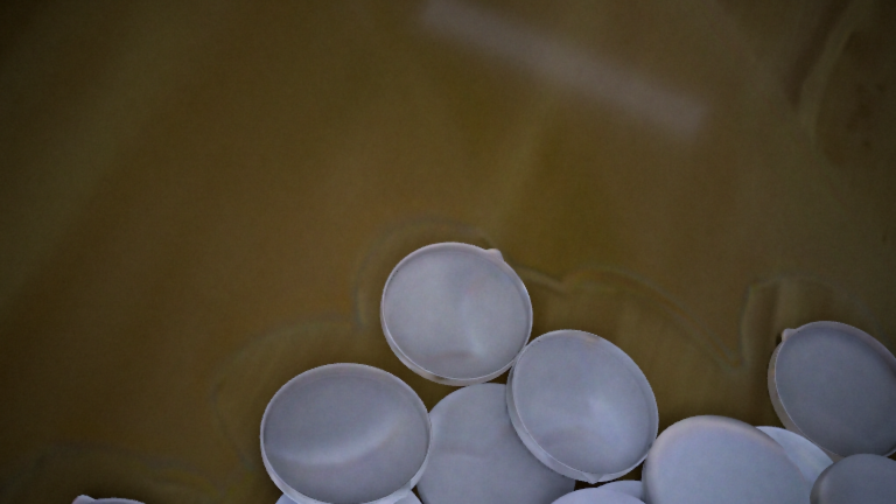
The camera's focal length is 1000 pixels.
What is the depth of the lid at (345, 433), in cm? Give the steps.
Real span ≈ 5.5 cm
Edges: (260, 433), (432, 433)
Apparent span = 432 − 260 = 172 px
Distance = focal length × real span / apparent span = 1000 × 5.5 / 172 = 32.0 cm
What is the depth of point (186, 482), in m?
0.316
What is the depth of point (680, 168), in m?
0.412
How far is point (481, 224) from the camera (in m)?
0.382
